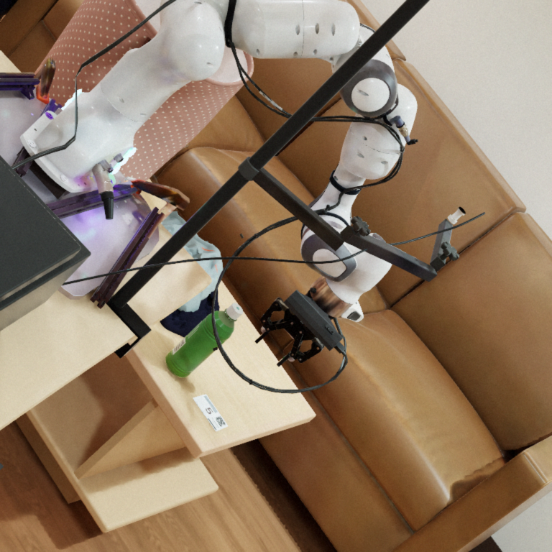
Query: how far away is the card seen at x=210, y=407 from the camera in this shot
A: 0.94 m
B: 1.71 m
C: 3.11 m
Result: C: 3.11 m
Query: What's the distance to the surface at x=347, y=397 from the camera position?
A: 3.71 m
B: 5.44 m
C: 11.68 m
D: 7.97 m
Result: A: 3.71 m
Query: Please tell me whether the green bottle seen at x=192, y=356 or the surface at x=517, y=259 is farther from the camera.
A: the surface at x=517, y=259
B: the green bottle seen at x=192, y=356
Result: A: the surface at x=517, y=259
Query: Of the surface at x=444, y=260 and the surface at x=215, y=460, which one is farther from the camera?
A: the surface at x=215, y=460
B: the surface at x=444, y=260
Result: A: the surface at x=215, y=460
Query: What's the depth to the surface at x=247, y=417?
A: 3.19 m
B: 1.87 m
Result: A: 3.19 m
